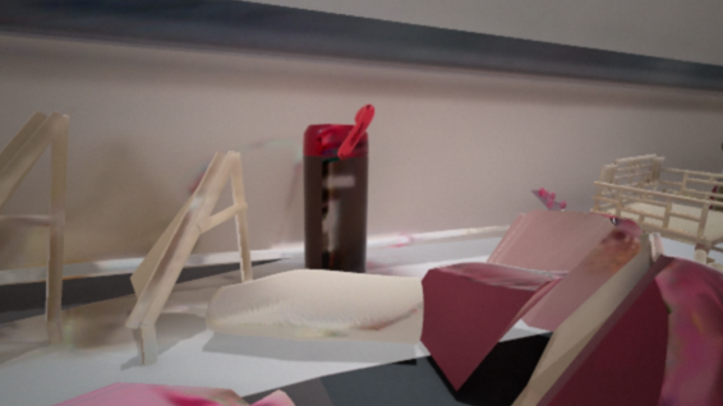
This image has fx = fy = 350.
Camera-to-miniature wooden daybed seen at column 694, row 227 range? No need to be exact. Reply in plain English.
37 cm, roughly.
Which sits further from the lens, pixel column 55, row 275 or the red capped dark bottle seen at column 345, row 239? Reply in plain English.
Probably the red capped dark bottle seen at column 345, row 239.
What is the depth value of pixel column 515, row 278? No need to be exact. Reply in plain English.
Estimated at 23 cm.
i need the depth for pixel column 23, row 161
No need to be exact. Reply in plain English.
Looks like 22 cm.
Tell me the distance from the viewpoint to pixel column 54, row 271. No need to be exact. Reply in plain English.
Roughly 25 cm from the viewpoint.
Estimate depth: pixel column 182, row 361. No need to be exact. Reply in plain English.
Looks like 24 cm.
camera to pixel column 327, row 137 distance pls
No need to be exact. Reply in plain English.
The camera is 32 cm from pixel column 327, row 137.
